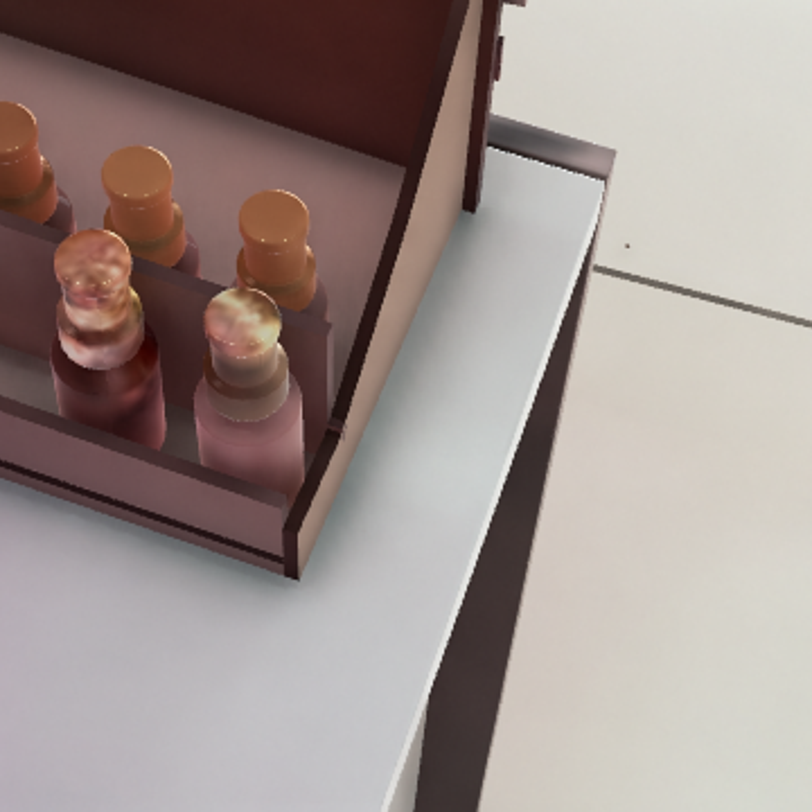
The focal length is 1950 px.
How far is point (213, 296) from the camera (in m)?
0.34
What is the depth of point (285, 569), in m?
0.37
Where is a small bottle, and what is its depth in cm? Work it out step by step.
Position in the image: (98, 307)
Edge pixels: (52, 346), (155, 336)
Apparent size = sqrt((155 - 52)**2 + (346 - 336)**2) = 103 px
Actual size ~ 1.8 cm
Distance from the camera = focal length * actual size / apparent size = 1950 * 1.8 / 103 = 34.1 cm
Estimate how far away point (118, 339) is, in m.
0.34
